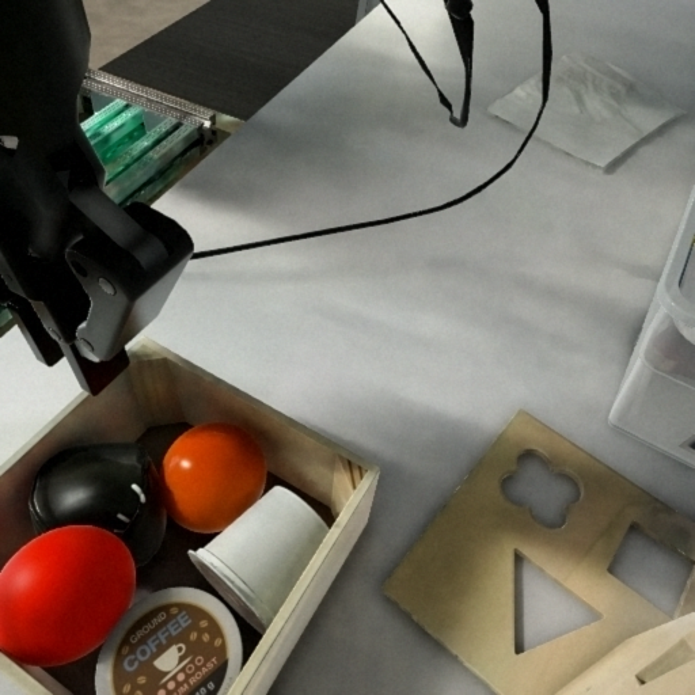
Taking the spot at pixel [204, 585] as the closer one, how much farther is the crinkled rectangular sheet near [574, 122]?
Approx. 11.0 in
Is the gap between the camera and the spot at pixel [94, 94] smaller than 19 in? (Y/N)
N
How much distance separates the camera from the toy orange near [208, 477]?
Approx. 9.5 in
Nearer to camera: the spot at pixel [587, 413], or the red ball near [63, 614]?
The red ball near [63, 614]
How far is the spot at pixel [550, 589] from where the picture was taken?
Approx. 10.8 in
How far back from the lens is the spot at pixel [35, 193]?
Approx. 5.8 in
